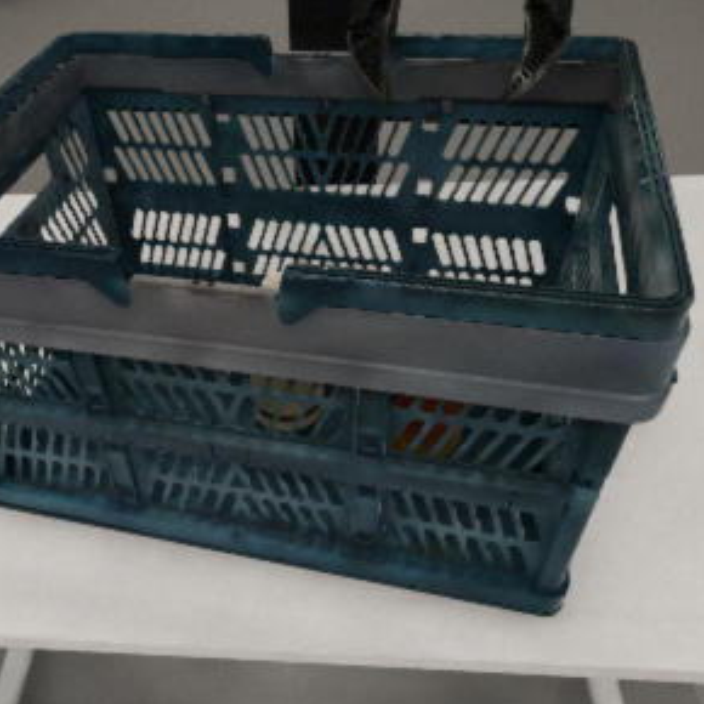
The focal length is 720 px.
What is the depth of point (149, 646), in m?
0.484
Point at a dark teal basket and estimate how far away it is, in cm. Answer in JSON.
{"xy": [151, 338], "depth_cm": 38.3}
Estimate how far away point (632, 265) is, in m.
0.390
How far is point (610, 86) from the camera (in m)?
0.500
